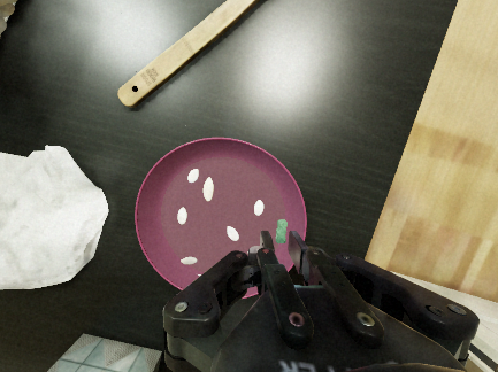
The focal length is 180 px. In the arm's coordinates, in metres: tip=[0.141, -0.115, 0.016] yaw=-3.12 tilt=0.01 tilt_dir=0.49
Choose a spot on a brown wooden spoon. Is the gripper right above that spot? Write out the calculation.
Brown wooden spoon: at (197, 37)
Spot straight below the gripper: (272, 224)
Offset right in the image ~ -0.083 m
Offset up in the image ~ 0.193 m
Image right, in the arm's axes = (cos(yaw), sin(yaw)) = (cos(-3.12), sin(-3.12)) = (-1.000, -0.022)
Image up, in the arm's axes = (-sin(yaw), cos(yaw)) = (0.022, -1.000)
Move = offset right * image right + offset up * image up = -0.083 * (-1.000, -0.022) + 0.193 * (0.022, -1.000) = (0.087, -0.191) m
Goal = tip + move = (0.141, -0.115) + (0.087, -0.191) = (0.228, -0.306) m
Distance to move = sqrt(0.087**2 + (-0.191)**2) = 0.210 m
Lined up (within 0.02 m)? 0.210 >= 0.02, so no
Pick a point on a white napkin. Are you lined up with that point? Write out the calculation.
White napkin: at (52, 223)
Spot straight below the gripper: (272, 224)
Offset right in the image ~ -0.259 m
Offset up in the image ~ -0.002 m
Image right, in the arm's axes = (cos(yaw), sin(yaw)) = (cos(-3.12), sin(-3.12)) = (-1.000, -0.022)
Image up, in the arm's axes = (-sin(yaw), cos(yaw)) = (0.022, -1.000)
Move = offset right * image right + offset up * image up = -0.259 * (-1.000, -0.022) + (-0.002) * (0.022, -1.000) = (0.259, 0.008) m
Goal = tip + move = (0.141, -0.115) + (0.259, 0.008) = (0.400, -0.107) m
Distance to move = sqrt(0.259**2 + 0.008**2) = 0.259 m
Lined up (within 0.02 m)? 0.259 >= 0.02, so no
